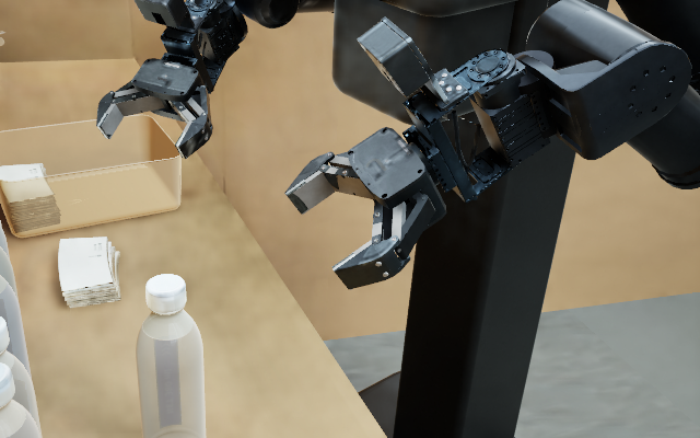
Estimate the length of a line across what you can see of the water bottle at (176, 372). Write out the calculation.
True size ≈ 5.6 cm
Endpoints: (136, 374), (204, 371)
Apparent size = √((204 − 136)² + (374 − 371)²) = 68 px
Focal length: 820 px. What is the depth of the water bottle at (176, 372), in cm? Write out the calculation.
Depth = focal length × true size / apparent size = 820 × 5.6 / 68 = 67.5 cm
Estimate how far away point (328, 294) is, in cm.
219.3
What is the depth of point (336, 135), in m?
1.965
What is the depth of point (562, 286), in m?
2.422
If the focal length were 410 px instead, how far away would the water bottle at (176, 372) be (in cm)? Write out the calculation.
Depth = focal length × true size / apparent size = 410 × 5.6 / 68 = 33.8 cm
